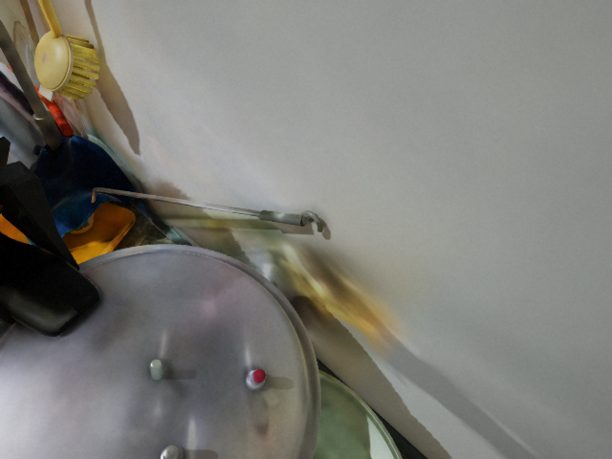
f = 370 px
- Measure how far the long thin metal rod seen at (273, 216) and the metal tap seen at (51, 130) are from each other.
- 48.2 centimeters
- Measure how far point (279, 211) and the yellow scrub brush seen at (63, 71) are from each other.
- 30.1 centimeters
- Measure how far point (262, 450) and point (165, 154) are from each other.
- 36.9 centimeters
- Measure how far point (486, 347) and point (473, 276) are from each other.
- 7.0 centimeters
